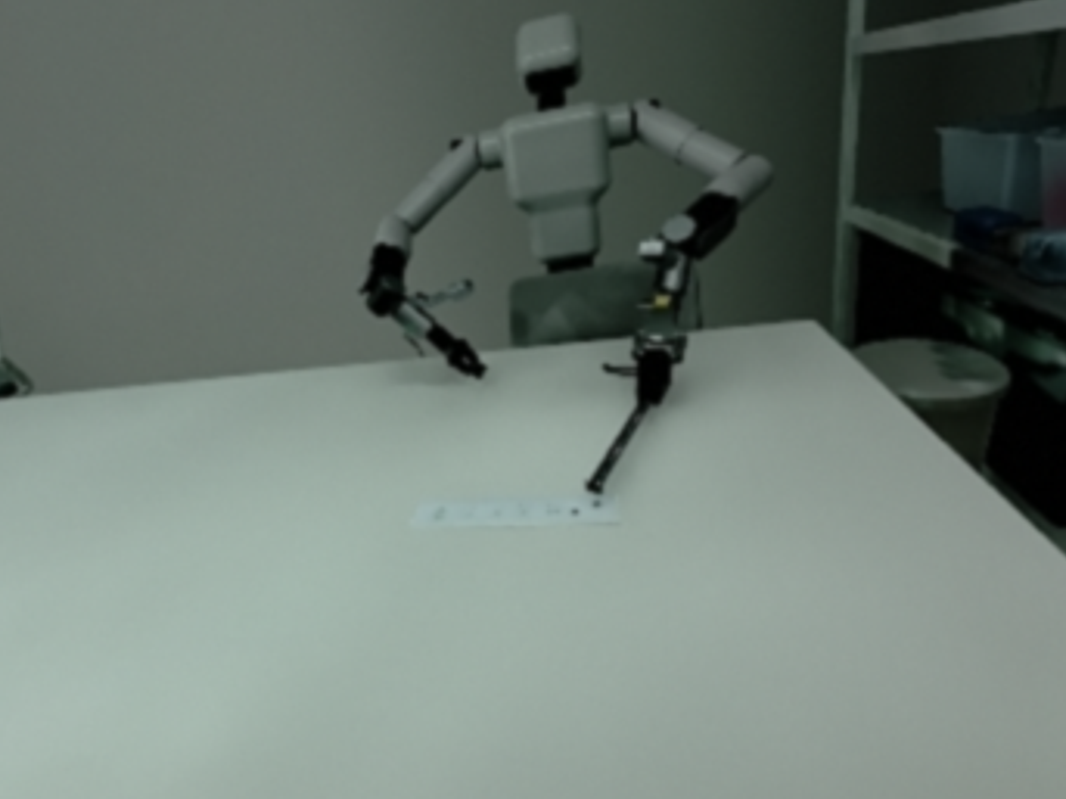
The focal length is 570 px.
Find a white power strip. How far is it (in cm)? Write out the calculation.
Location: (517, 511)
Edge pixels: (416, 515), (618, 509)
Span in pixels = sqrt((618 - 416)**2 + (515 - 509)**2) = 202 px
Real span ~ 29.3 cm
Depth = focal length * real span / span in pixels = 570 * 29.3 / 202 = 82.7 cm
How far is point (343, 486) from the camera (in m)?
0.983
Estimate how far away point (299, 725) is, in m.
0.591
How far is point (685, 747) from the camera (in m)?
0.503
